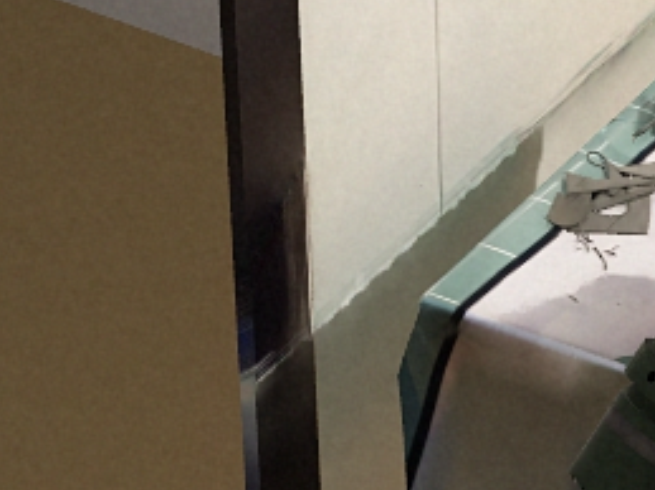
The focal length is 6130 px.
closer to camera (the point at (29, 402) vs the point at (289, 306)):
the point at (289, 306)
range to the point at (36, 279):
17.6 feet
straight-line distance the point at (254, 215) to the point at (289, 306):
0.3 feet
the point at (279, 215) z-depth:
13.2 feet
